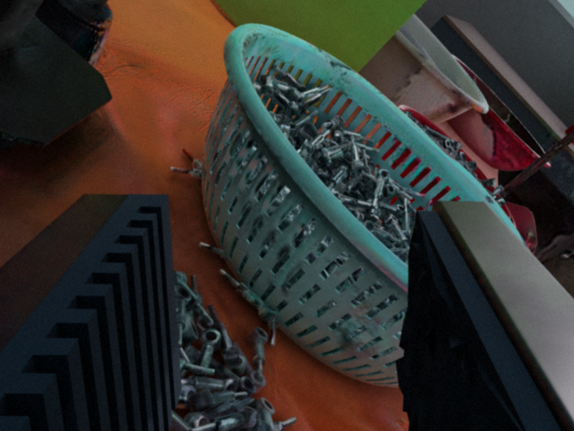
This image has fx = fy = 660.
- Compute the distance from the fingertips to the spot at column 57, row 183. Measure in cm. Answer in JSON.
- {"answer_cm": 30.1}
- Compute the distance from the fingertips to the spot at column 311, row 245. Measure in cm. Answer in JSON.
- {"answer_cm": 26.9}
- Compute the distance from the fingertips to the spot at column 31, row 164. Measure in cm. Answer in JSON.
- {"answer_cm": 30.4}
